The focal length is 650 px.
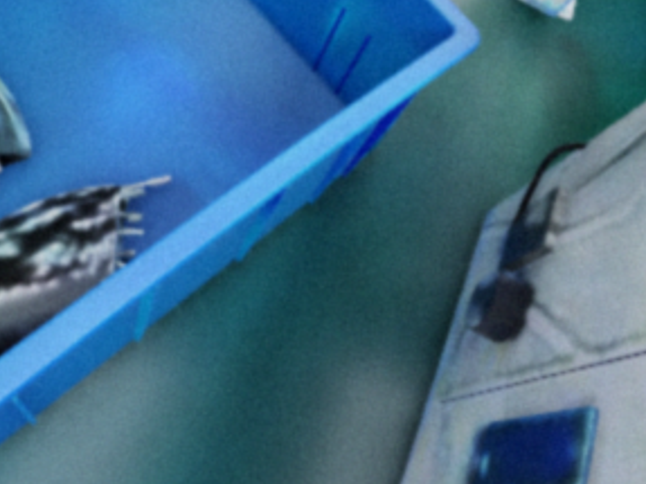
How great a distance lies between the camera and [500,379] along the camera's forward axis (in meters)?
0.412

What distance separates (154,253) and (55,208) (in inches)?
6.60

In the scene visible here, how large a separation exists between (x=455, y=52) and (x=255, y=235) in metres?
0.179

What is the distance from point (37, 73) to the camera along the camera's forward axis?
49.5 centimetres

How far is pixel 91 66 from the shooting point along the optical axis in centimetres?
51.0

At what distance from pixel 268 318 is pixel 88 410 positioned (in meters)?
0.137

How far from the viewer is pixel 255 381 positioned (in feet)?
1.577

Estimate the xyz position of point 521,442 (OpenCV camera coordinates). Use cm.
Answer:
(10.2, 10.2, 35.4)

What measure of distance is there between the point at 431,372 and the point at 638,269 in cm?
22.3

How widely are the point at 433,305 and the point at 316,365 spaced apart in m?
0.113

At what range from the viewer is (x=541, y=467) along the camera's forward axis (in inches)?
12.91

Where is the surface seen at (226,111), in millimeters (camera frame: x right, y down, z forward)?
(-80, -109, 534)

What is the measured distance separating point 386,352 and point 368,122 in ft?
0.687

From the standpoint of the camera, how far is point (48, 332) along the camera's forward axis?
289 mm

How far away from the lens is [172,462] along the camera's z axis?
44.8cm

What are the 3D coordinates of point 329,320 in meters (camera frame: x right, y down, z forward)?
(0.005, 0.059, 0.513)

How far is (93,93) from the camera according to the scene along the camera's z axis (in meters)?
0.503

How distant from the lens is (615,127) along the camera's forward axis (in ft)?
1.395
